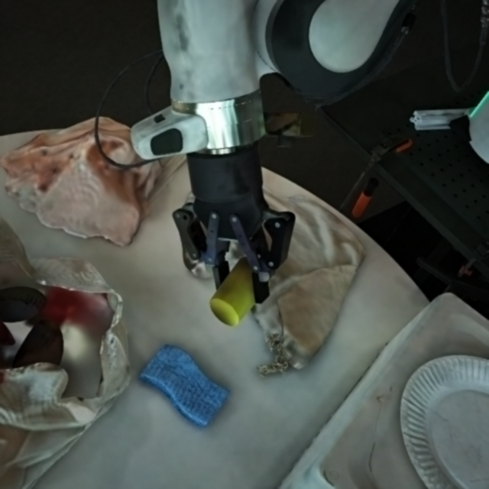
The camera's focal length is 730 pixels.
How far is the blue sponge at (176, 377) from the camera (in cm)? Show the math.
True size ≈ 10.8 cm
Edge pixels: (153, 358), (217, 411)
Size in pixels = sqrt((217 - 153)^2 + (411 - 358)^2) = 83 px
Distance from the camera = focal length * true size / size in pixels = 730 * 10.8 / 83 = 95.0 cm
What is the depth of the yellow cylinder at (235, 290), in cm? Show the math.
True size ≈ 4.1 cm
Edge pixels: (223, 281), (254, 304)
Size in pixels = sqrt((254 - 223)^2 + (304 - 281)^2) = 39 px
Distance from the camera = focal length * true size / size in pixels = 730 * 4.1 / 39 = 76.7 cm
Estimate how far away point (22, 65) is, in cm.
235.2
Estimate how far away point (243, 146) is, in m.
0.71
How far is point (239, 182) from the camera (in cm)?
71.6
